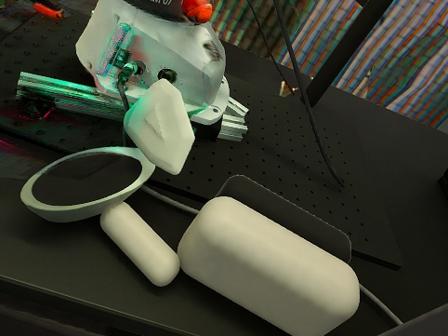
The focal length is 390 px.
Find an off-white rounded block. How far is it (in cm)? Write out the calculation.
Position in the image: (231, 241)
Edge pixels: (198, 214), (357, 307)
Size in the image = √((357 − 198)² + (307 − 214)²) = 184 px
Actual size ≈ 15.8 cm
Distance = focal length × actual size / size in the image = 390 × 15.8 / 184 = 33.5 cm
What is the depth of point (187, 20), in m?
0.459
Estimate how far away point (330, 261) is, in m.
0.353
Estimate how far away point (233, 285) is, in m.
0.354
